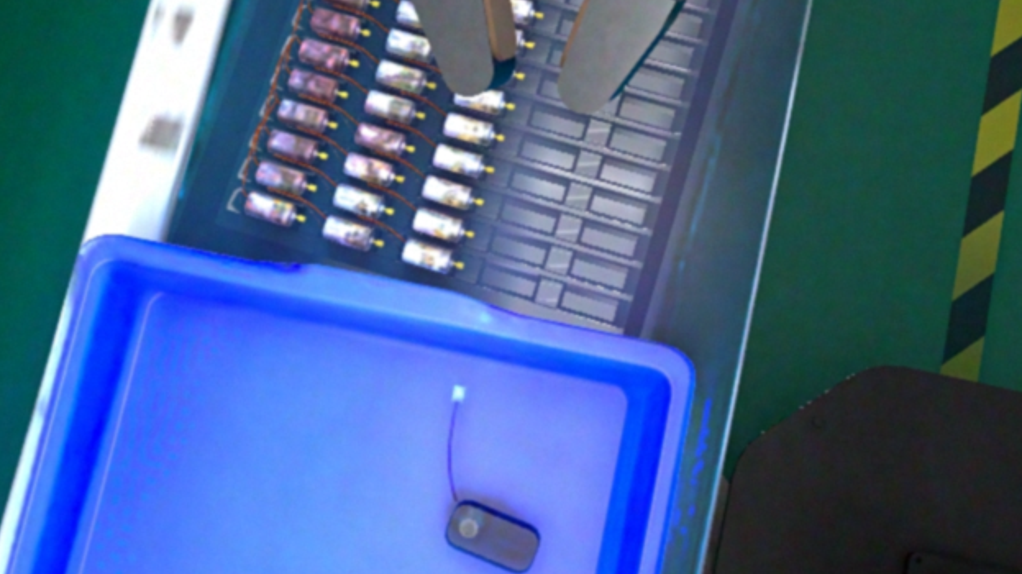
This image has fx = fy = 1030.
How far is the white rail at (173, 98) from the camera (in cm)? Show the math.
Physical size ≈ 4.4 cm
Endpoints: (126, 85), (203, 107)
Apparent size = √((203 − 126)² + (107 − 85)²) = 80 px
Depth = focal length × physical size / apparent size = 1030 × 4.4 / 80 = 56.6 cm
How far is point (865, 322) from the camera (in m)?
1.26
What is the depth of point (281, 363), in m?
0.52
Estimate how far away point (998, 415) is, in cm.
99.2
